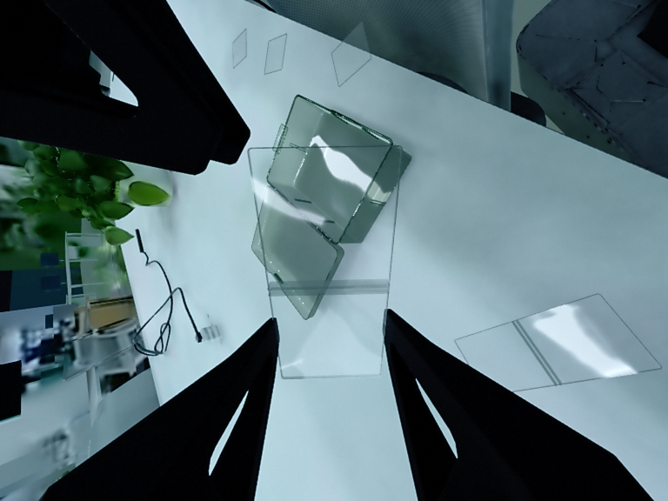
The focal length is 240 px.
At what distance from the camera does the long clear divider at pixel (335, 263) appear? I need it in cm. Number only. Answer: 9.4
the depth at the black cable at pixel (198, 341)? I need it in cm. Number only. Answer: 51.9
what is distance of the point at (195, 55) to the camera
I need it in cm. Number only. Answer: 7.4
